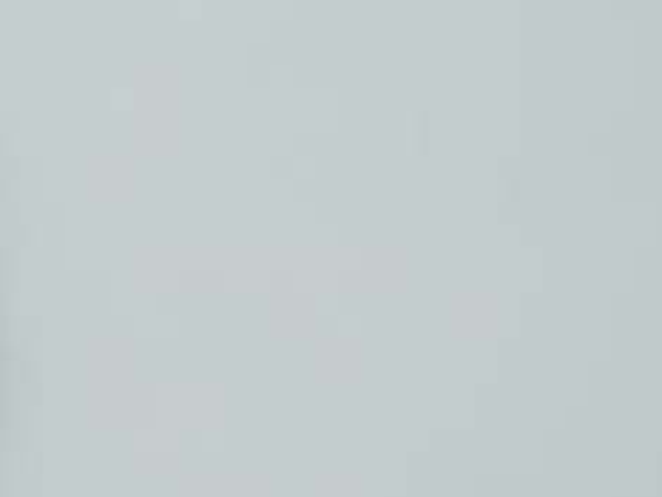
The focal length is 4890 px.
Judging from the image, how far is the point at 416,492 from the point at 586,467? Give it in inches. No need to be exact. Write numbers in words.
one inch
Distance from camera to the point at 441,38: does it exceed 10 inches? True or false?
true
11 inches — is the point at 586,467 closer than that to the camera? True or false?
false
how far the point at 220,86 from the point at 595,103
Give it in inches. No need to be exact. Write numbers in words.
two inches
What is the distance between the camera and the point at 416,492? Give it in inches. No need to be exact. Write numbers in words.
twenty-four inches
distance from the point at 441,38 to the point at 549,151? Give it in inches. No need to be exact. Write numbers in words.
one inch
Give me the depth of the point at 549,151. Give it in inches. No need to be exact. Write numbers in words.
twenty-six inches
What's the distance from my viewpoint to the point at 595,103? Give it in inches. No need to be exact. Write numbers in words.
twenty-six inches
